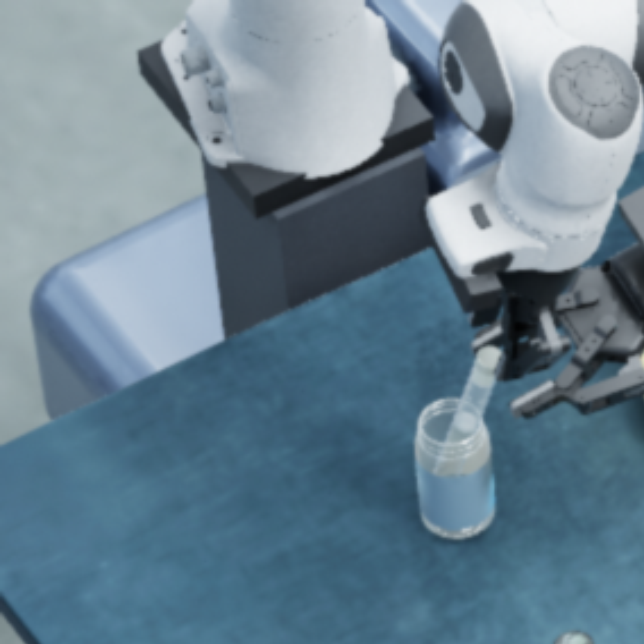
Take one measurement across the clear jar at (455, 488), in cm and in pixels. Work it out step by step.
Actual size ≈ 11.4 cm
Endpoints: (449, 399), (459, 539)
Size in the image = √((459 − 449)² + (539 − 399)²) = 140 px
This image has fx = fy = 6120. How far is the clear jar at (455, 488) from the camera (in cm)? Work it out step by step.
Distance from the camera = focal length × actual size / size in the image = 6120 × 11.4 / 140 = 498.3 cm
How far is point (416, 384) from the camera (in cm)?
492.4
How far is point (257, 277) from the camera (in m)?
5.168
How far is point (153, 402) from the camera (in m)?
4.913
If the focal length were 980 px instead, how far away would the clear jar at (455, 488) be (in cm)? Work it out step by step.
Distance from the camera = focal length × actual size / size in the image = 980 × 11.4 / 140 = 79.8 cm
